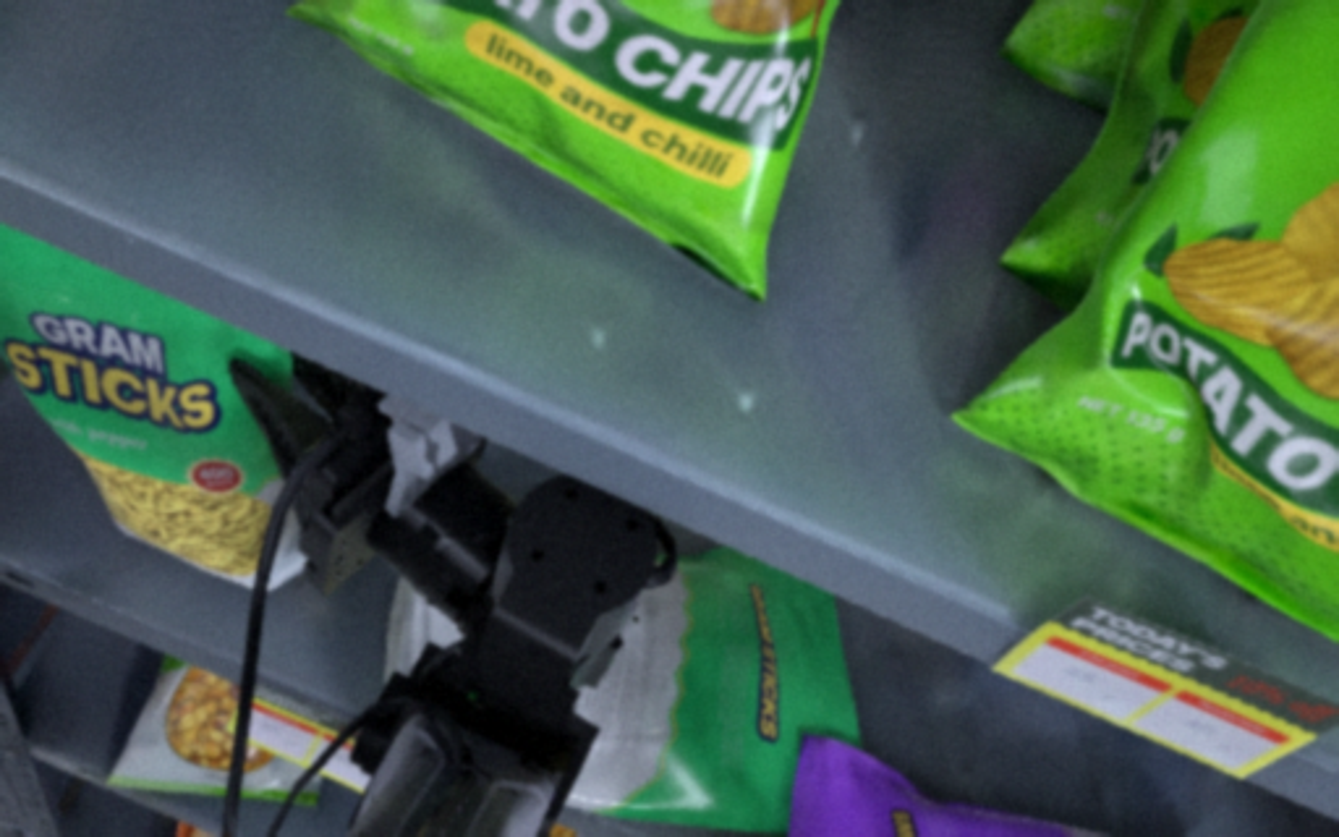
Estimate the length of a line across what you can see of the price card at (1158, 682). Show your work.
Real span ~ 10.2 cm
Edges: (1036, 629), (1300, 745)
Span in the image = sqrt((1300 - 1036)**2 + (745 - 629)**2) = 288 px
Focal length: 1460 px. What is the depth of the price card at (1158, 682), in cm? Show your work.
Depth = focal length * real span / span in the image = 1460 * 10.2 / 288 = 51.7 cm
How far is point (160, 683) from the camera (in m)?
1.135
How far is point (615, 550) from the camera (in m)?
0.548
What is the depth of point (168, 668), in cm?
113.7
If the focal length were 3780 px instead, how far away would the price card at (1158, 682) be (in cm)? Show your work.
Depth = focal length * real span / span in the image = 3780 * 10.2 / 288 = 133.9 cm
